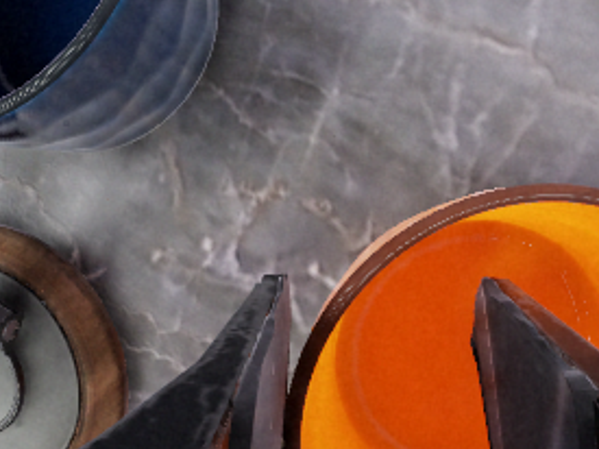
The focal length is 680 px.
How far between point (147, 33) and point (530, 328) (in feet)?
0.302

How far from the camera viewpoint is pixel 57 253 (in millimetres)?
198

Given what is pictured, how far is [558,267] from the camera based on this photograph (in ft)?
0.596

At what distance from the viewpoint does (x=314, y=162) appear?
0.195 metres

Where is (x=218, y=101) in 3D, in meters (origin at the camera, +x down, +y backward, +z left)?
(-0.036, -0.197, 0.024)

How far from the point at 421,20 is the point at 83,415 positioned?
153mm

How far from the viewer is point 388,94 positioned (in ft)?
0.632

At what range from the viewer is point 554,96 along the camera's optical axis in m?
0.189

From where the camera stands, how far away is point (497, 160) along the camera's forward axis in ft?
0.625

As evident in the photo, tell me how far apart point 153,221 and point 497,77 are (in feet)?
0.359

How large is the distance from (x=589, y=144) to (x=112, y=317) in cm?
15.1

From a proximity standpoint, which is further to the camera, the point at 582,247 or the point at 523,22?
the point at 523,22

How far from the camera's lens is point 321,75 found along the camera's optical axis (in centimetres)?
19.4

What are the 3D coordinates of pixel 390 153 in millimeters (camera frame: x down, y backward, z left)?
(-20, -193, -26)

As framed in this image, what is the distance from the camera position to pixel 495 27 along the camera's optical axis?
18.9cm
